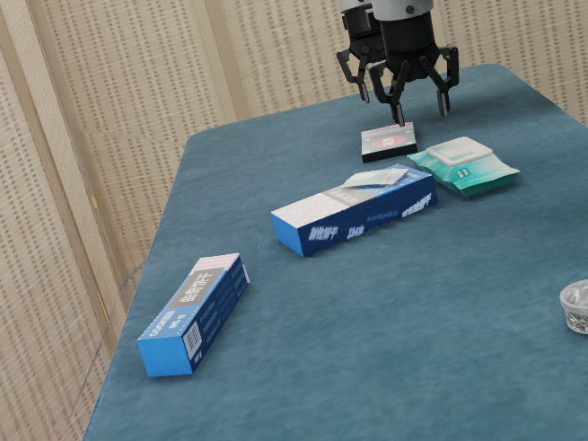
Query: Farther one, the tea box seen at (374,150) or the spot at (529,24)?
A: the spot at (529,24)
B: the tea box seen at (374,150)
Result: A
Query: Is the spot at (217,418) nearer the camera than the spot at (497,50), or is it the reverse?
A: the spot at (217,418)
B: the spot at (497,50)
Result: A
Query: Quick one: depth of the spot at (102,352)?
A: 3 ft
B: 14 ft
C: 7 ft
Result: C
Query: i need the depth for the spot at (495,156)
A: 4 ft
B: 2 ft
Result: A
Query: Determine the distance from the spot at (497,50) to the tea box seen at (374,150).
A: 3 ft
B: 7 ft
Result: A
